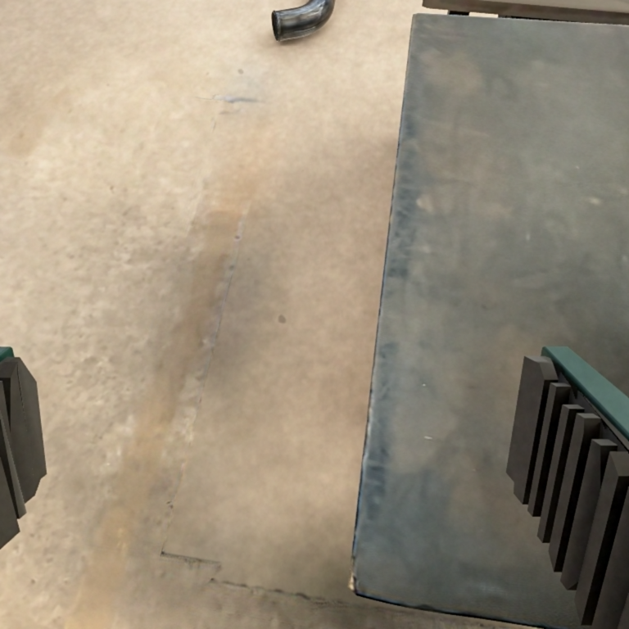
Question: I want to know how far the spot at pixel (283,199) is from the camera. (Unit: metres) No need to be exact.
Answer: 1.7

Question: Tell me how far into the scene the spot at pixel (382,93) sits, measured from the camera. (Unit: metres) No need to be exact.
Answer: 1.8

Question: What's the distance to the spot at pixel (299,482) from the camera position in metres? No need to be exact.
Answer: 1.3

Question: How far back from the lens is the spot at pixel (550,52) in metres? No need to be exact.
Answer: 0.6

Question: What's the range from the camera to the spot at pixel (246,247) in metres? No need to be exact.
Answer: 1.6

